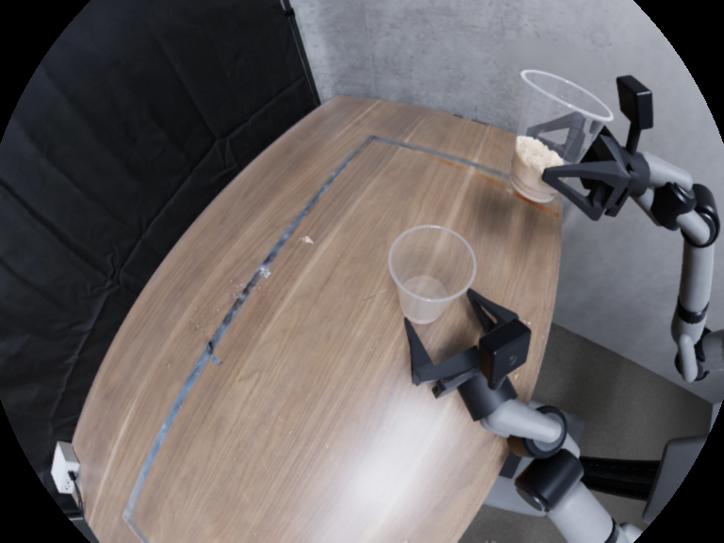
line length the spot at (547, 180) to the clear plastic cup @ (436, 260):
17.3 cm.
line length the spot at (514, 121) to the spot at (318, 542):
96.2 cm.
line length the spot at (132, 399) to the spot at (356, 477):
43.8 cm.
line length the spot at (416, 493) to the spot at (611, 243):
94.6 cm.
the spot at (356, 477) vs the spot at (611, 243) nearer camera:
The spot at (356, 477).
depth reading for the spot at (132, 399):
32.8 cm.
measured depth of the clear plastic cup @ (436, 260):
33.3 cm.
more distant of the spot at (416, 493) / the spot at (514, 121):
The spot at (514, 121).
